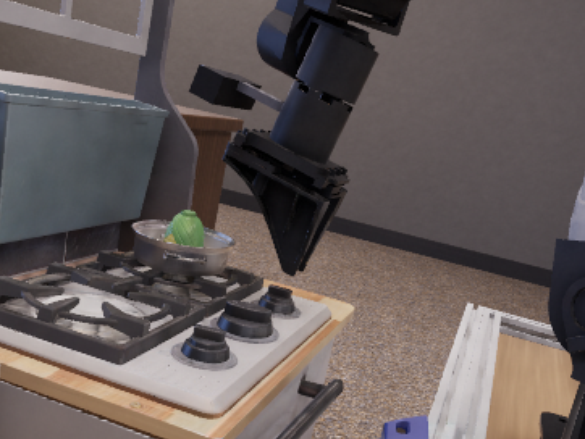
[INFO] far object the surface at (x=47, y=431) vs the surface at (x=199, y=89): The surface at (x=199, y=89).
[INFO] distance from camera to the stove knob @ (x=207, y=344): 49.1 cm.
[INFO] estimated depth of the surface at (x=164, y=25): 75.4 cm.
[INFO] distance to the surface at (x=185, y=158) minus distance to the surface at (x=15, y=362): 30.1 cm.
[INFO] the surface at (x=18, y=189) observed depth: 56.1 cm.
